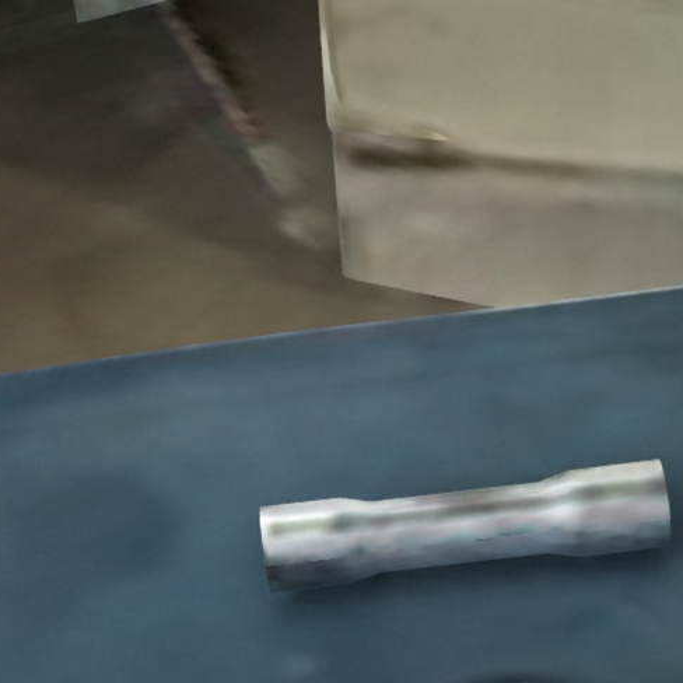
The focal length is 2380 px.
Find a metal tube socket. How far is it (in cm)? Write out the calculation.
Location: (333, 529)
Edge pixels: (263, 550), (668, 502)
Size in the image = √((668 − 263)² + (550 − 502)²) = 408 px
Actual size ≈ 7.1 cm
Distance = focal length × actual size ÷ size in the image = 2380 × 7.1 ÷ 408 = 41.4 cm
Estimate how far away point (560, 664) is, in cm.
40.3
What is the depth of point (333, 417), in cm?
47.7
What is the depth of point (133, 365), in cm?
50.1
